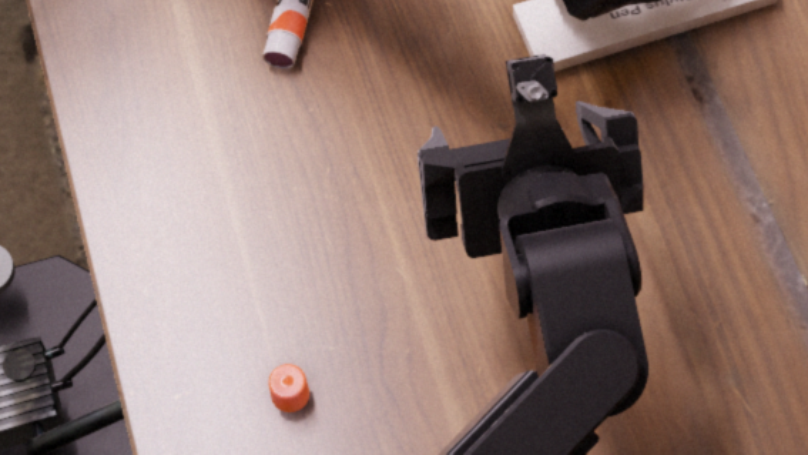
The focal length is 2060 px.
(1) What gripper opening do I need for the orange cap located at (294, 380)?
Solution: 3cm
